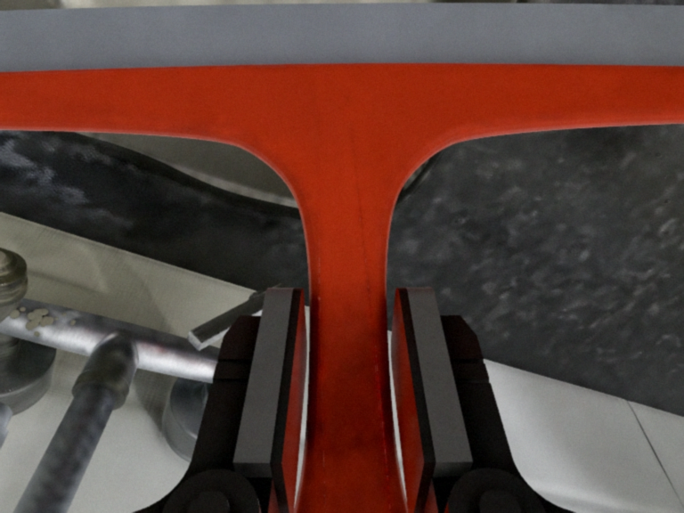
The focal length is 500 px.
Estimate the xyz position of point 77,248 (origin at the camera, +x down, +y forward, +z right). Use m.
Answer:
(-0.007, 0.457, -0.242)

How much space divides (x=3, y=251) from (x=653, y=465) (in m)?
0.663

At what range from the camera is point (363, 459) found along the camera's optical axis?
91mm

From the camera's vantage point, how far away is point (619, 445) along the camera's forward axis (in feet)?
1.867

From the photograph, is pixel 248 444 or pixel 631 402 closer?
pixel 248 444

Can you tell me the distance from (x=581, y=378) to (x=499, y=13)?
0.589 meters

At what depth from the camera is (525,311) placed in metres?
0.537

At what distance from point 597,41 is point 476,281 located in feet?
1.324

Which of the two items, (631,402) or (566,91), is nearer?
(566,91)

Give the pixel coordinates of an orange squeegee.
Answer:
[364, 77]

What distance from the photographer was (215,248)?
479 millimetres

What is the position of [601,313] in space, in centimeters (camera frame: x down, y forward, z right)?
(6.2, 54.1, 28.2)

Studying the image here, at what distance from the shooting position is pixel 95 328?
1.033ft

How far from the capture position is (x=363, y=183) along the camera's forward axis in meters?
0.105

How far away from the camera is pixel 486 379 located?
83 millimetres

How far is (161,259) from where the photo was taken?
0.487 metres

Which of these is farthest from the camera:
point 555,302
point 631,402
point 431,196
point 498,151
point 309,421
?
point 631,402

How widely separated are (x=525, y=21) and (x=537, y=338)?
0.500 m
